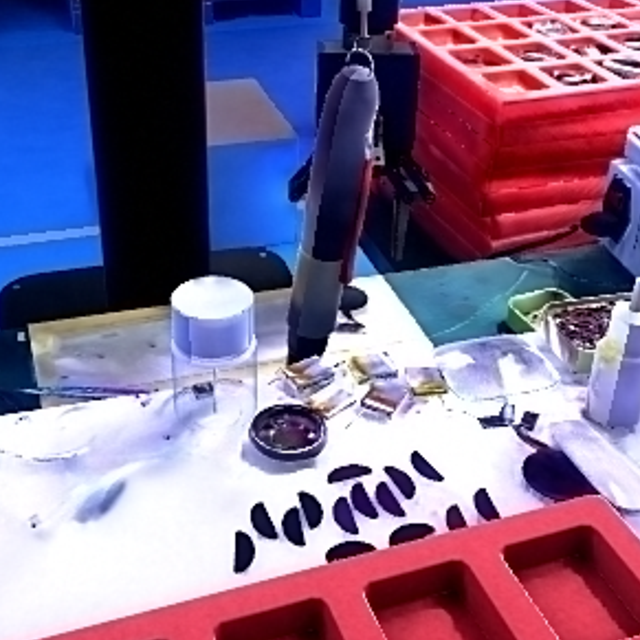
Guess how far the red tray seen at (500, 31) is from the lens. Give it in mm. Just the number. 1242
Point (115, 45) is how far from the camera? Give it in mm. Just the number. 1143
What's the 3D distance point (115, 45) to the red tray seen at (500, 31)? Give it in mm. Just the number. 502
Less than 700 millimetres between the lens and point (557, 133)? Write 1 for yes and 0 for no. 0
Is distance camera to point (399, 315) smaller than 500 millimetres? Write 1 for yes and 0 for no. 0
